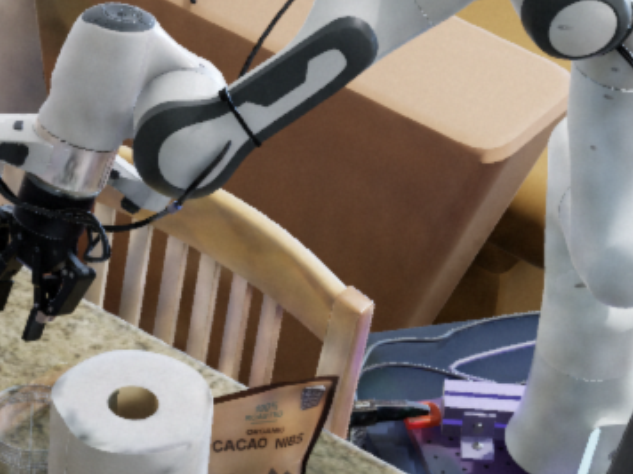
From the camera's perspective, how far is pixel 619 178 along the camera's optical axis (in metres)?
4.19

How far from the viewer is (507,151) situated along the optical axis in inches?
200.78

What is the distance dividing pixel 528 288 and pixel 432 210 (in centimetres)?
40.5

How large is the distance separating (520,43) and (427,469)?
121.1 cm

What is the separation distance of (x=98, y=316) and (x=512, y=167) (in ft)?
3.15

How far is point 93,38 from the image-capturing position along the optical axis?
402.2 cm

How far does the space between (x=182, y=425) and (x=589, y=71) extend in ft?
2.01

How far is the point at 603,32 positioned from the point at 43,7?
5.134ft

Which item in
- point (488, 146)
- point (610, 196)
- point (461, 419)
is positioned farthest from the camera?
point (488, 146)

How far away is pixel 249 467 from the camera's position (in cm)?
403.8

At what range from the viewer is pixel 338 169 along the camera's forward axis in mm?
5251

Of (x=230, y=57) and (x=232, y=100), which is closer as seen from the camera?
(x=232, y=100)

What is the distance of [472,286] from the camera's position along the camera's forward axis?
18.048ft

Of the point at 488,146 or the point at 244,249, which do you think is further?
the point at 488,146

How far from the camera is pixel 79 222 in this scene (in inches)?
159.98

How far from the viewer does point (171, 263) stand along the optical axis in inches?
176.45

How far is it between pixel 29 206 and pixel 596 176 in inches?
22.63

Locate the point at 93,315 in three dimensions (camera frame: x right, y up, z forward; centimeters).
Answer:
(-23.4, -8.2, 436.0)

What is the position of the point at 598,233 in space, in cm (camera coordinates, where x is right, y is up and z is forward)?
(28.4, 0.4, 419.9)

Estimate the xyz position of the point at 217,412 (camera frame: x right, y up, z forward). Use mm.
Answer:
(-95, -169, 4001)

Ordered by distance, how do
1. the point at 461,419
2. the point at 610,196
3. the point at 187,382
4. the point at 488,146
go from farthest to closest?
the point at 488,146 > the point at 461,419 > the point at 610,196 > the point at 187,382

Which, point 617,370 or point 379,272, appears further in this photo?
point 379,272

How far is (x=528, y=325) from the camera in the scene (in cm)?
476.2
